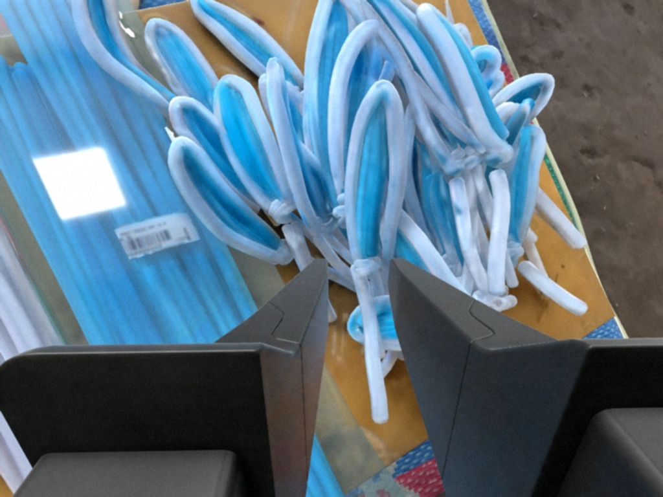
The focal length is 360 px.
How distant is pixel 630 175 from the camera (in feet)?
3.152

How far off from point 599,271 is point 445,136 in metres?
0.934

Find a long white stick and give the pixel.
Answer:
[22, 321]

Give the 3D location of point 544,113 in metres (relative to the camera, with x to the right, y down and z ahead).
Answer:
(0.546, -0.345, 0.926)

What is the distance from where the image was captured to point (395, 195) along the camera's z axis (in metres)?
0.149

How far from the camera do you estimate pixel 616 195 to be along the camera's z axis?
0.935m

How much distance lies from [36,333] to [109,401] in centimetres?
16.4

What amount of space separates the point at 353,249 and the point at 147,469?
0.430ft

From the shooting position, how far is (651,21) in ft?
3.621

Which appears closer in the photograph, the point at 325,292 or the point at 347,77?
the point at 325,292

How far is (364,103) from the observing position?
0.482ft

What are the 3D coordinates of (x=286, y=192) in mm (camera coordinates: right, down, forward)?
(-21, -26, 167)

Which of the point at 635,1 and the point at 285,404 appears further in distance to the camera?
the point at 635,1

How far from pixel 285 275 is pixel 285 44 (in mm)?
148

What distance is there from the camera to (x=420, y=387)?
0.086 meters

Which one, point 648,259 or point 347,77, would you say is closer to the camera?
point 347,77

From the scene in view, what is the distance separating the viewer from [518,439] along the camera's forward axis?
0.050 m

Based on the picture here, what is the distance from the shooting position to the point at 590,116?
96.4cm
